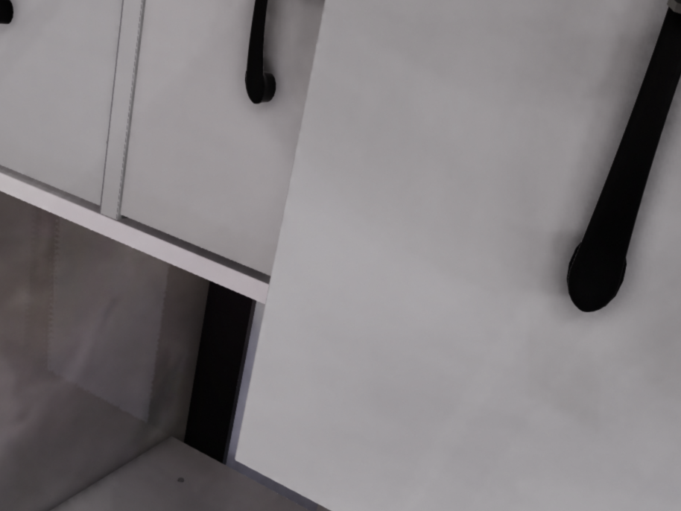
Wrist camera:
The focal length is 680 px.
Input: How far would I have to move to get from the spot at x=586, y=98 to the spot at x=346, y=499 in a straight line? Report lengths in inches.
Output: About 5.1 in.
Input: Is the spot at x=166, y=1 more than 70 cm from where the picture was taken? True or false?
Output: False.
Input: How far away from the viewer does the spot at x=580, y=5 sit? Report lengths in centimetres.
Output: About 14.6 cm.
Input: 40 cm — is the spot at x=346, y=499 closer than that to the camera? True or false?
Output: True.
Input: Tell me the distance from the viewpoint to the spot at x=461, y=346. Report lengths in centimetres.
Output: About 17.4 cm.
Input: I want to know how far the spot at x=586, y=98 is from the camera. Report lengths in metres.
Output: About 0.149 m.
